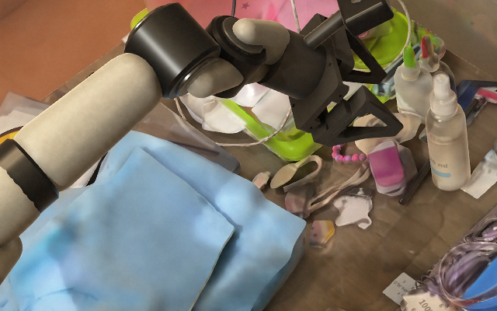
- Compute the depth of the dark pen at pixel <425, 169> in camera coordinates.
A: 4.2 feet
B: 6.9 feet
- A
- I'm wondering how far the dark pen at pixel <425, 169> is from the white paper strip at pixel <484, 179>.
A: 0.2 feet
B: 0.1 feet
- A
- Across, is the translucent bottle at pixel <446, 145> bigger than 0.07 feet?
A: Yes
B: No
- A
